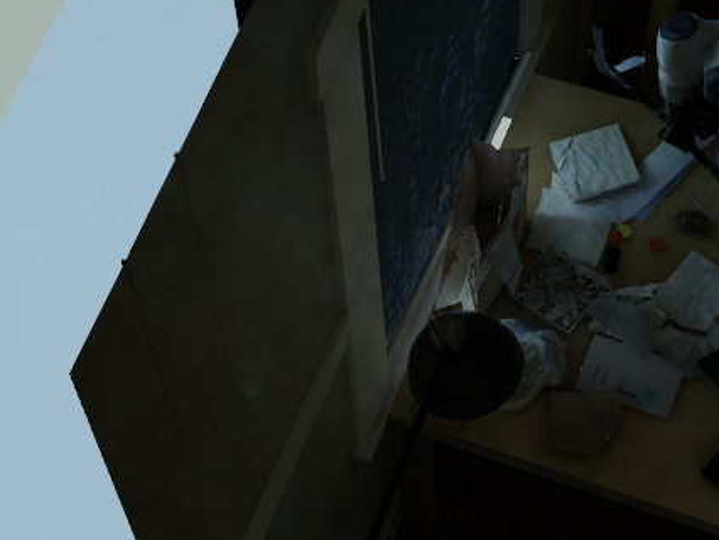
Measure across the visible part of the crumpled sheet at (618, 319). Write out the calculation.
Physical size ≈ 15.6 cm
Edge pixels: (590, 305), (658, 340)
Size in pixels = sqrt((658 - 590)^2 + (340 - 305)^2) = 76 px
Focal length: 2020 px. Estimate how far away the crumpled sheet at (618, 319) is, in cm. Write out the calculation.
Depth = focal length * physical size / size in pixels = 2020 * 15.6 / 76 = 414.6 cm
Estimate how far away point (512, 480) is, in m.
4.925
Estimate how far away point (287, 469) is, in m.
3.672
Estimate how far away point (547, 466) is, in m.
4.131
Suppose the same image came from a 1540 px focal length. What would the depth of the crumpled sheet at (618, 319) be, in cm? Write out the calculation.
Depth = focal length * physical size / size in pixels = 1540 * 15.6 / 76 = 316.1 cm
